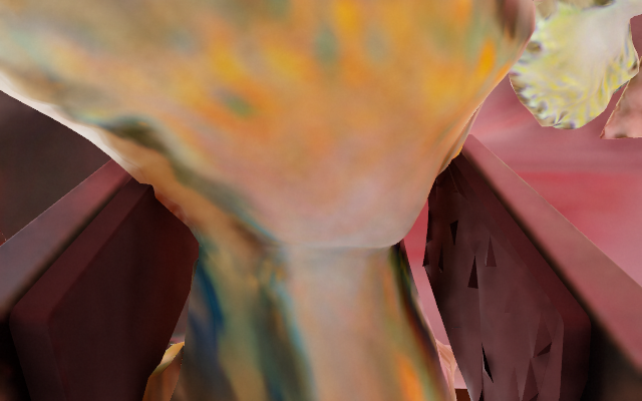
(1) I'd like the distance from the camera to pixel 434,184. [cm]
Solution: 7.4 centimetres
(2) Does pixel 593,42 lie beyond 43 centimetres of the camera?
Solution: No
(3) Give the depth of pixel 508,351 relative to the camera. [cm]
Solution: 4.5 centimetres
